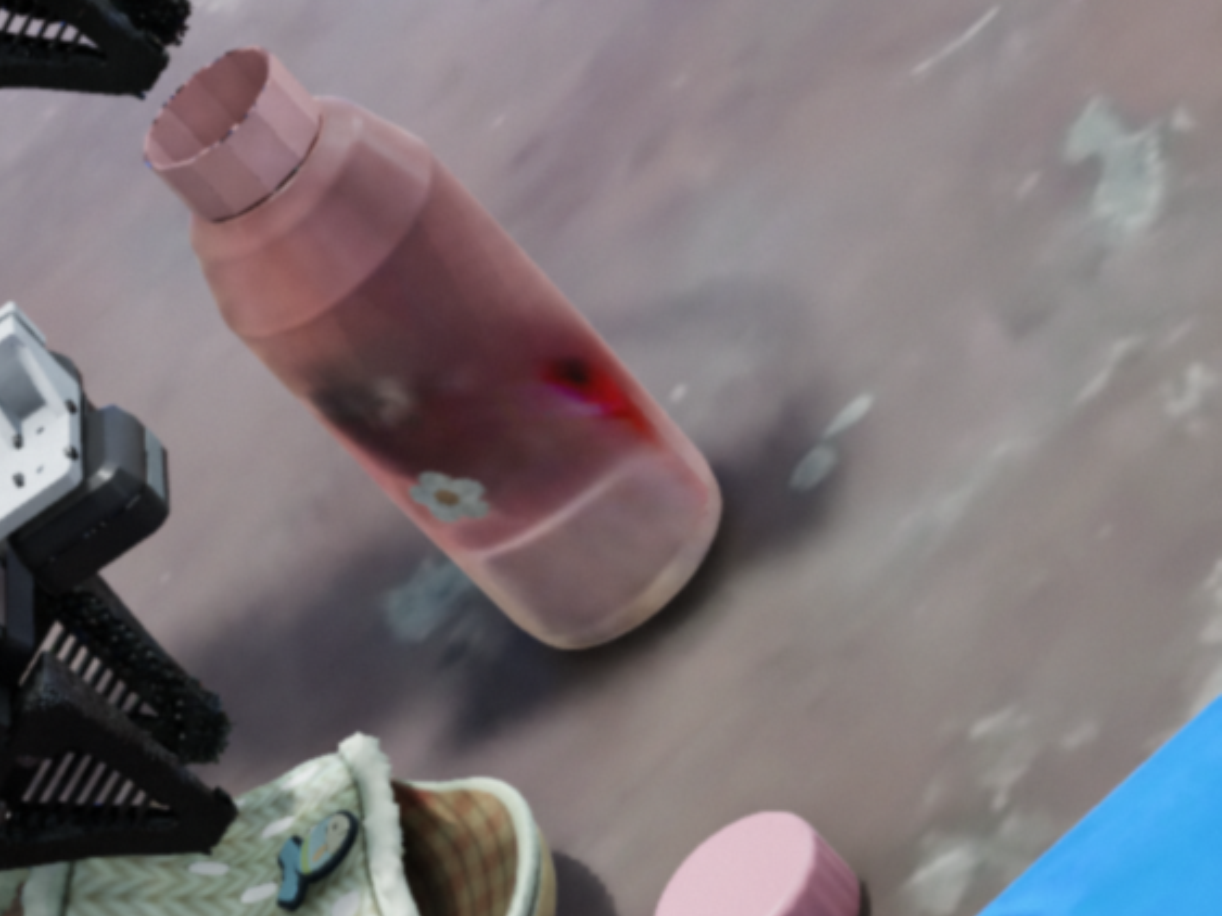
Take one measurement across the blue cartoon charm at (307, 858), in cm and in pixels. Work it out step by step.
Actual size: about 2.9 cm
Edges: (280, 888), (350, 812)
Size in the image = sqrt((350 - 280)^2 + (888 - 812)^2) = 103 px
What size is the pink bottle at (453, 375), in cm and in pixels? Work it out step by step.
Actual size: about 20.9 cm
Edges: (186, 80), (663, 606)
Size in the image = sqrt((663 - 186)^2 + (606 - 80)^2) = 710 px
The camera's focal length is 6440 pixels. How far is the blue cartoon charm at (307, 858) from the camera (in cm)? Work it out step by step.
Distance = focal length * actual size / size in the image = 6440 * 2.9 / 103 = 181.3 cm
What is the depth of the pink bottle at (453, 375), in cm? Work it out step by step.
Distance = focal length * actual size / size in the image = 6440 * 20.9 / 710 = 189.6 cm
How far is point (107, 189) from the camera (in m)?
2.333
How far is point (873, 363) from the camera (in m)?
1.919
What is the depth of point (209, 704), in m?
1.809
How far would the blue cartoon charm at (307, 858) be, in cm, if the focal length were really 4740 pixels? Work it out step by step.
Distance = focal length * actual size / size in the image = 4740 * 2.9 / 103 = 133.5 cm
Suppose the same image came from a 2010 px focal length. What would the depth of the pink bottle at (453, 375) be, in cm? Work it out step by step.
Distance = focal length * actual size / size in the image = 2010 * 20.9 / 710 = 59.2 cm
